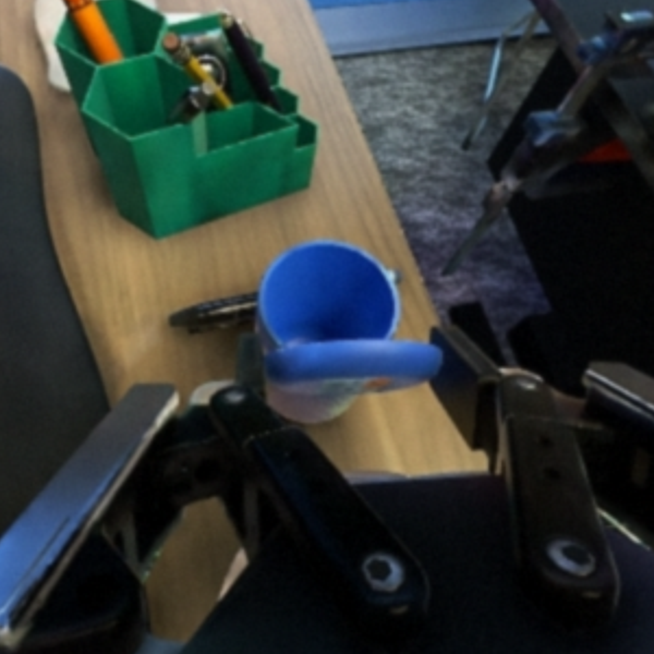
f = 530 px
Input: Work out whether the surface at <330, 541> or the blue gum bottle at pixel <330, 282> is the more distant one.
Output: blue gum bottle at pixel <330, 282>
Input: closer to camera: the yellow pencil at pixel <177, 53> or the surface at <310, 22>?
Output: yellow pencil at pixel <177, 53>
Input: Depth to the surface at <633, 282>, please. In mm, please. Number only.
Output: 475
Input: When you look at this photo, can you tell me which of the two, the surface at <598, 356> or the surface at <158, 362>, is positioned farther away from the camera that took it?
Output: surface at <598, 356>
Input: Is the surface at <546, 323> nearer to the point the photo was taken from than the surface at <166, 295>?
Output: no
